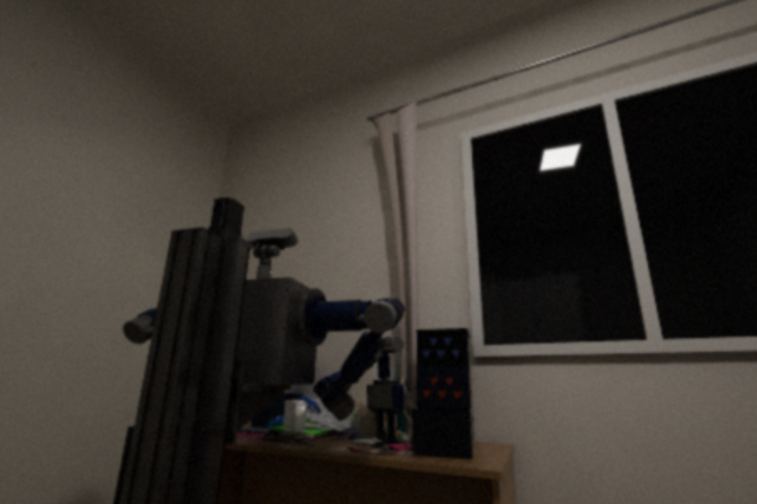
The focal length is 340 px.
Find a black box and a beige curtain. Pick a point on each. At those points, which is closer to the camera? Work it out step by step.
Black box: at (419, 429), depth ≈ 99.0 cm
Beige curtain: at (411, 173), depth ≈ 149.0 cm
Comparison: 99.0 < 149.0
Closer to the camera: black box
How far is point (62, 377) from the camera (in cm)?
138.8
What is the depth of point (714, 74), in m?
1.204
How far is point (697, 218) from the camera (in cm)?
112.7
